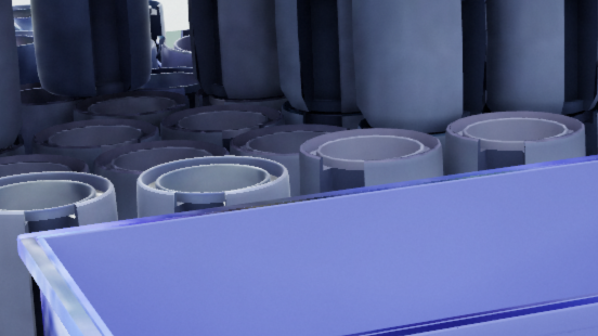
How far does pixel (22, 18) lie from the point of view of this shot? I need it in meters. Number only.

1.501

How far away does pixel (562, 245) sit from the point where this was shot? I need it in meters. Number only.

0.907

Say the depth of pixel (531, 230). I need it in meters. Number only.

0.898

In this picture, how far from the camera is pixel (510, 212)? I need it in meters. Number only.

0.891

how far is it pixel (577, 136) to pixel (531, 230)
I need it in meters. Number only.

0.123

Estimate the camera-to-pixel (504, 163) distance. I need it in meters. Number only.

0.997

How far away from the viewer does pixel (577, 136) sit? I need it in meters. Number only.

0.999

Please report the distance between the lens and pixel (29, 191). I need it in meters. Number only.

0.951

